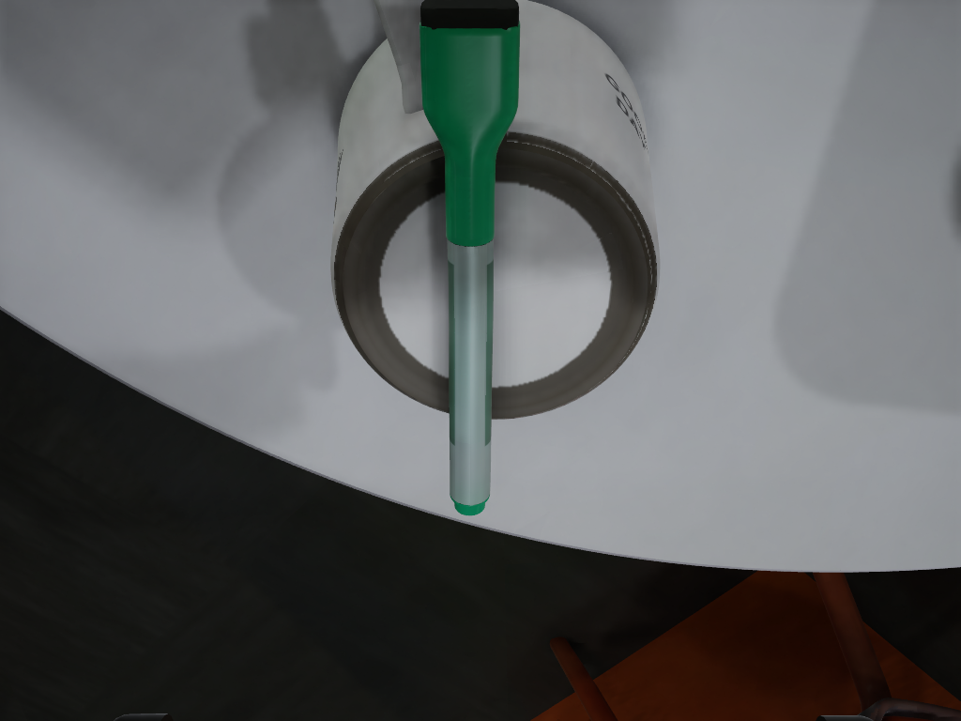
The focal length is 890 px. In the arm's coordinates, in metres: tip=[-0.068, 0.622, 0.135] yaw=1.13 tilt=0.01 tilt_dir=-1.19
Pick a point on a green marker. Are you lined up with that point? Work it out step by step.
Green marker: pixel (465, 329)
Spot straight below the gripper: (490, 370)
Offset right in the image ≈ -0.006 m
Offset up in the image ≈ 0.013 m
Image right, in the arm's axes = (cos(yaw), sin(yaw)) = (cos(1.13), sin(1.13)) = (0.427, 0.904)
Image up, in the arm's axes = (-sin(yaw), cos(yaw)) = (-0.904, 0.427)
Move = offset right * image right + offset up * image up = -0.006 * (0.427, 0.904) + 0.013 * (-0.904, 0.427) = (-0.014, 0.000) m
New position = tip + move = (-0.068, 0.622) + (-0.014, 0.000) = (-0.082, 0.622) m
Length of the move = sqrt((-0.014)^2 + 0.000^2) = 0.014 m
Lined up (within 0.02 m)? 0.014 < 0.02, so yes
